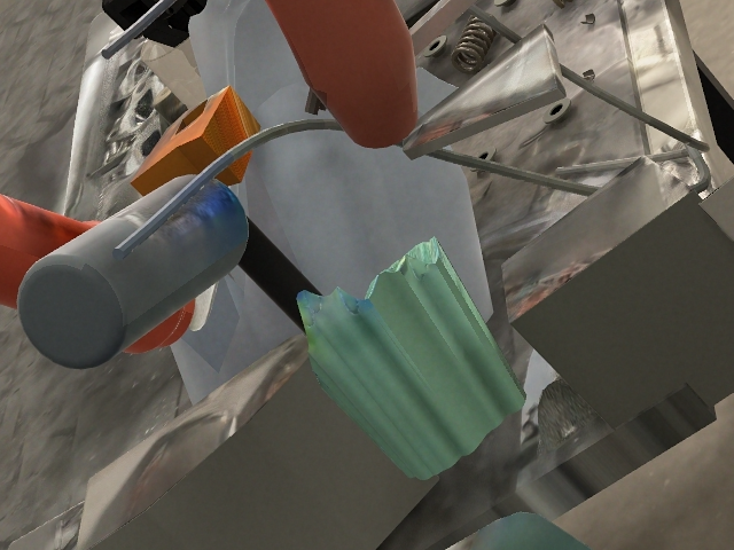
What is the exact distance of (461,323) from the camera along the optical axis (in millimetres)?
1173

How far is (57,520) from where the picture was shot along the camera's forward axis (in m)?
1.708

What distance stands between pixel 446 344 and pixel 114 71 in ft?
4.222

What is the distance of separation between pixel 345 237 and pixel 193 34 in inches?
5.98

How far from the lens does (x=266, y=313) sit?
53.95 inches

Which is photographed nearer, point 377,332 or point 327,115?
point 377,332

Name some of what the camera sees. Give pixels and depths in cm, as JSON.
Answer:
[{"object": "grey spring retainer", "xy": [562, 110], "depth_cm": 163.4}, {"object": "valve spring", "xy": [482, 53], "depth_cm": 181.6}, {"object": "green plastic packaging", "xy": [426, 343], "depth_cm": 116.9}]

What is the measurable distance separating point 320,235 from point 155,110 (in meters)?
0.909

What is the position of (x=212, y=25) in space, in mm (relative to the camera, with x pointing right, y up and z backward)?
(-93, 150, -1346)

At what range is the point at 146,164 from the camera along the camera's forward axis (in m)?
1.310

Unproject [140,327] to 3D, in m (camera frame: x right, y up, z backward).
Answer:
(-0.115, -0.027, -1.137)

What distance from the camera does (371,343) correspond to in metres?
1.151

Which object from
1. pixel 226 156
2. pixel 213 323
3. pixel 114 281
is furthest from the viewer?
pixel 213 323

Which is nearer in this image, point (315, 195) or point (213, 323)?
point (315, 195)

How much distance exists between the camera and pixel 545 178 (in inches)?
52.63

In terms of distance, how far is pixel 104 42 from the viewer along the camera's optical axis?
2528 mm

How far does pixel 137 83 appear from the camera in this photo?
2318 millimetres

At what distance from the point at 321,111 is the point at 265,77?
86 mm
